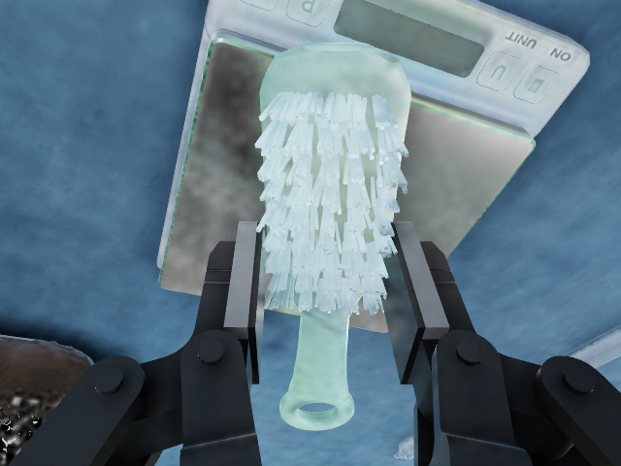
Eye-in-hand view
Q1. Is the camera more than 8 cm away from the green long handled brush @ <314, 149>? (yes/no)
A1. Yes

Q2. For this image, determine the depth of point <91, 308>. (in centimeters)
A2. About 20.4 cm

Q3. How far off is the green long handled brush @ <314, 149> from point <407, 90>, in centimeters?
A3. About 2.4 cm

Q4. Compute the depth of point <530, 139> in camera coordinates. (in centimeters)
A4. About 13.8 cm

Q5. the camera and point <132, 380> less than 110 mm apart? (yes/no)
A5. Yes

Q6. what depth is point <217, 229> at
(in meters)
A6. About 0.154 m

